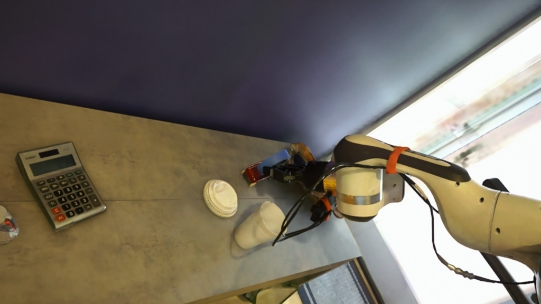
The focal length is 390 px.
What depth would a depth sensor at the camera report for the white round disc at (210, 205)?
(a) 935 mm
(b) 321 mm
(c) 548 mm
(d) 1597 mm

a

If you measured straight from the blue masking tape at (282, 156) to the white round disc at (210, 205) with a ruler, what would you get?
(a) 505 mm
(b) 236 mm
(c) 346 mm

b

If I'm looking through this camera, how far away is the white cup at (266, 220)?
(a) 1401 mm
(b) 969 mm
(c) 2025 mm

b

Tell me if pixel (299, 28) is nearer to the camera than 400 mm.
(a) No
(b) Yes

a

Pixel (11, 249) is how far from the camera?
(a) 924 mm
(b) 593 mm

b

